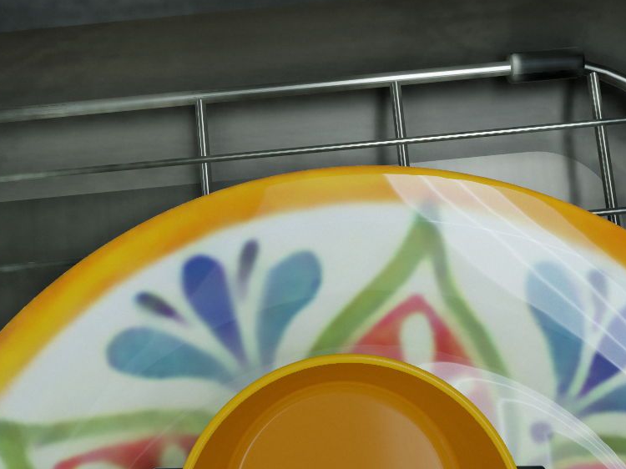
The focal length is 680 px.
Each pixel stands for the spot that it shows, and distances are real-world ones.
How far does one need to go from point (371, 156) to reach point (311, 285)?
61 millimetres

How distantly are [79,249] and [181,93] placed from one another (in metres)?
0.061

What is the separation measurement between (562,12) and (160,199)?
5.44 inches

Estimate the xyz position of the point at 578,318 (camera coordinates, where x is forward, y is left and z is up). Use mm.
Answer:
(180, -70, -22)

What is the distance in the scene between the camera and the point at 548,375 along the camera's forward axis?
0.600 feet

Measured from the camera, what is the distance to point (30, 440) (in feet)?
0.577

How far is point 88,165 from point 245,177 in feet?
0.171

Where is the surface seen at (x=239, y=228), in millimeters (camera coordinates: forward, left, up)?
(182, 20, 2)

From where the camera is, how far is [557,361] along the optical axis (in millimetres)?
182

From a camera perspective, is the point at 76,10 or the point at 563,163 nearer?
the point at 76,10

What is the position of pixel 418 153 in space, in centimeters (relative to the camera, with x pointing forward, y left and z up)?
(22.6, -3.5, 2.7)

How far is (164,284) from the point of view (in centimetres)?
18.1

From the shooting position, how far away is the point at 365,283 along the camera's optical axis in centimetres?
18.3

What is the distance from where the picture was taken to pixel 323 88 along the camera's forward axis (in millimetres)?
209

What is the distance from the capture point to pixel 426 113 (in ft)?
0.737

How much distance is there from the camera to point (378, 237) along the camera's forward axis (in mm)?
182

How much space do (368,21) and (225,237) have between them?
0.259ft

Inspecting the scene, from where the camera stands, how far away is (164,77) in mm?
215

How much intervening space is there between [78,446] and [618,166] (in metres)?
0.186

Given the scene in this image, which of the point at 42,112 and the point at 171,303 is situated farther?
the point at 42,112

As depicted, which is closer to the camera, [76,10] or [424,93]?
[76,10]
